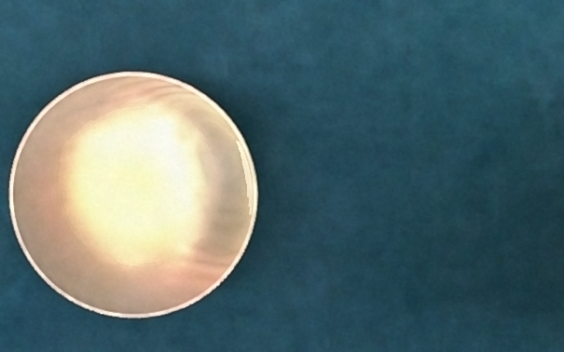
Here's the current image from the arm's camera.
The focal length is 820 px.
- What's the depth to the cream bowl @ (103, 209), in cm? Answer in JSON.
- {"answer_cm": 43.2}
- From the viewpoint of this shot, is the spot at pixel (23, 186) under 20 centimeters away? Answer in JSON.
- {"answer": false}
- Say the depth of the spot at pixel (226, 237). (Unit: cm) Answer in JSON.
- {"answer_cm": 41.5}
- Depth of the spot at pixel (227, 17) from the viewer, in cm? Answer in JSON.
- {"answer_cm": 43.2}
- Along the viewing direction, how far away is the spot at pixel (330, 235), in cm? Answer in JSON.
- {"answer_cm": 45.1}
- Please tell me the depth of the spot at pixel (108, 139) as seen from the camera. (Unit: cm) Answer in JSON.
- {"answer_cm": 42.6}
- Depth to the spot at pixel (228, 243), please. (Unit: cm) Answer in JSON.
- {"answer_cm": 40.8}
